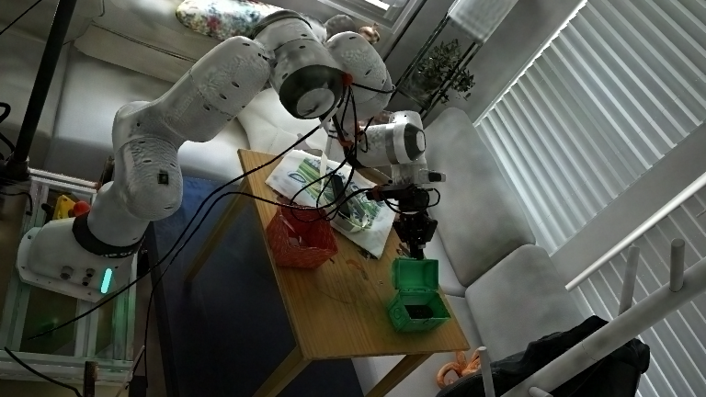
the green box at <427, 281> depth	1.49 m.
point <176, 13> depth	2.46 m.
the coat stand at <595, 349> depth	0.94 m.
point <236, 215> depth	1.65 m.
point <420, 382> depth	2.06 m.
